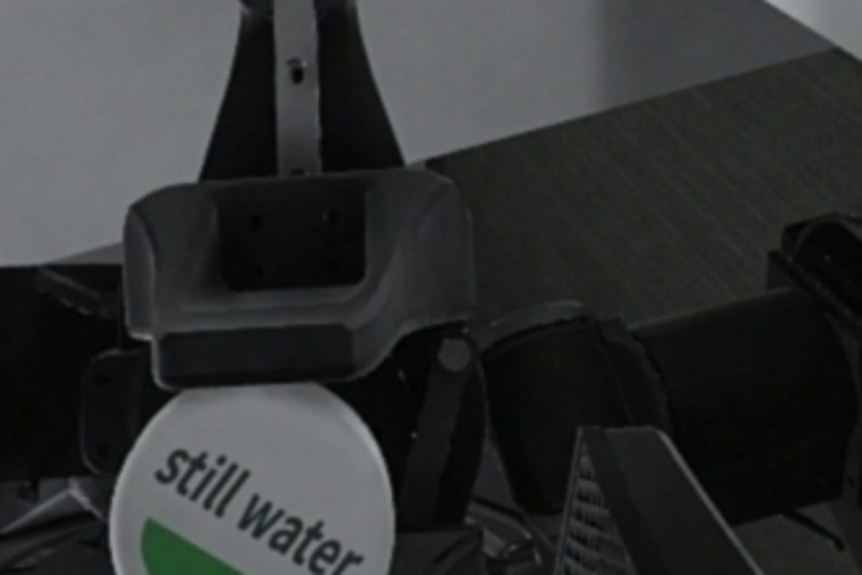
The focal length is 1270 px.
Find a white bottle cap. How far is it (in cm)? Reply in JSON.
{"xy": [299, 500], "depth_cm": 13.5}
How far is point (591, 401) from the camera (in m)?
0.534
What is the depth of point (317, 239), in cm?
20.0
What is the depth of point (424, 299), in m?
0.181
